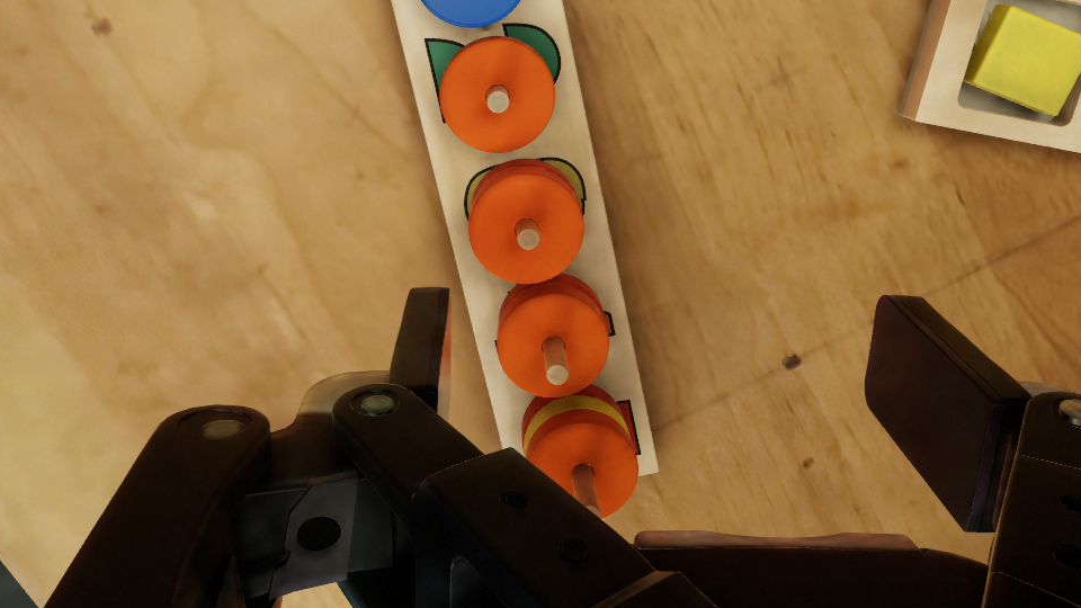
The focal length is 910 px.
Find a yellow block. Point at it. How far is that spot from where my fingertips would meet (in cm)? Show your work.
Where the fingertips would meet: at (647, 317), depth ≈ 17.1 cm
Yellow block: at (1035, 69), depth ≈ 29.4 cm
Ahead = object depth − fingertip depth = 29.4 − 17.1 = 12.3 cm
Right of the fingertips ≈ 14.6 cm
Down from the fingertips ≈ -6.2 cm
Straight-line distance = √(ahead² + right² + down²) = √(12.3² + 14.6² + (-6.2)²) = 20.1 cm
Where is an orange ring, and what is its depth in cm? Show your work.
Position in the image: (545, 189)
Edge pixels: (526, 166), (526, 283)
Size in the image = 283 − 166 = 117 px
True size ≈ 3.7 cm
Depth = focal length × true size ÷ size in the image = 910 × 3.7 ÷ 117 = 28.8 cm
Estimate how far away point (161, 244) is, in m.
0.32
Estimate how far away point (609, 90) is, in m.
0.31
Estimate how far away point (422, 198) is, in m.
0.32
